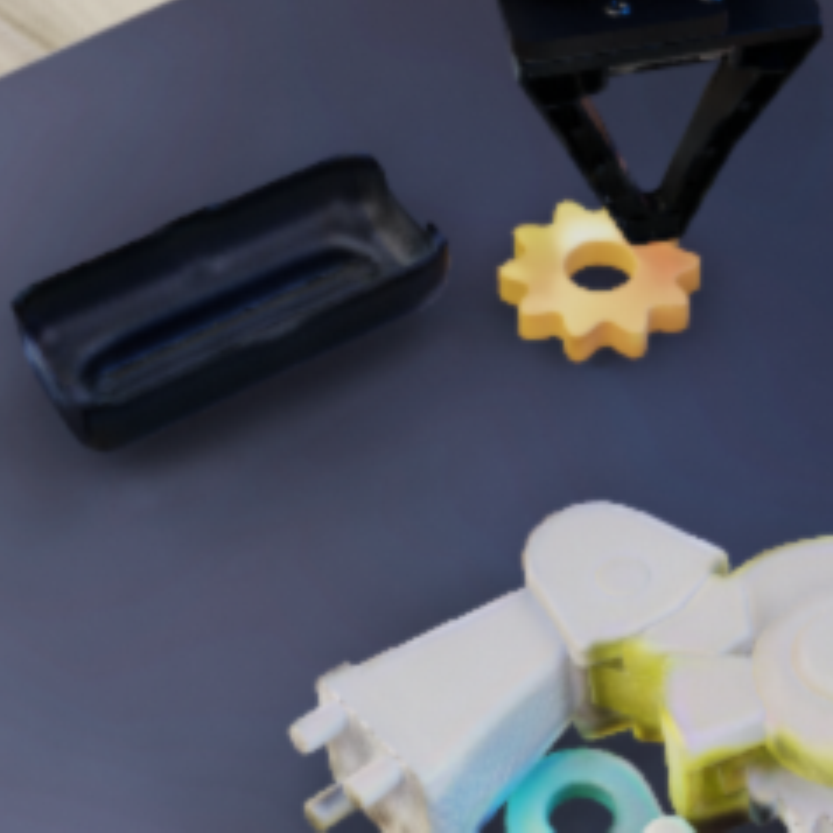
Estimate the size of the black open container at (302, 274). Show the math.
Real span ≈ 10.9 cm
Edges: (39, 384), (406, 213)
Apparent span = √((406 - 39)² + (384 - 213)²) = 405 px
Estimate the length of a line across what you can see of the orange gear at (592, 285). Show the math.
Real span ≈ 5.3 cm
Edges: (514, 252), (685, 325)
Apparent span = √((685 - 514)² + (325 - 252)²) = 186 px
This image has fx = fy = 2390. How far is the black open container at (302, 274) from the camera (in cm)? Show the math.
Distance = focal length · real span / apparent span = 2390 · 10.9 / 405 = 64.3 cm
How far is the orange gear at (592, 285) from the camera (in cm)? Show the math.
Distance = focal length · real span / apparent span = 2390 · 5.3 / 186 = 68.1 cm
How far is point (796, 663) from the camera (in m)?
0.51
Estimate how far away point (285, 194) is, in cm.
65.2
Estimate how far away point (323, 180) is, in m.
0.66
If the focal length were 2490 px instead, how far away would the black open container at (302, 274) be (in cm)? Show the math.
Distance = focal length · real span / apparent span = 2490 · 10.9 / 405 = 67.0 cm
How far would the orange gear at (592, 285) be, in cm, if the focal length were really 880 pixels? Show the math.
Distance = focal length · real span / apparent span = 880 · 5.3 / 186 = 25.1 cm
